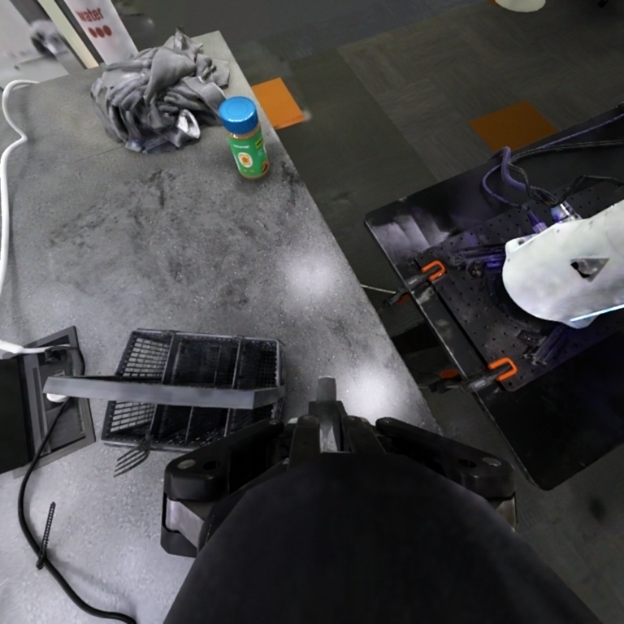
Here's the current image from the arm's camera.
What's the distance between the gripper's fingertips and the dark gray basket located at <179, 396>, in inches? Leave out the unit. 5.4
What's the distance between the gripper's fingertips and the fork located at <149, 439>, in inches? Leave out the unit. 9.1
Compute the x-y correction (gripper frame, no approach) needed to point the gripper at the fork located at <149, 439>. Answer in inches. left: 7.9 and down: 2.4
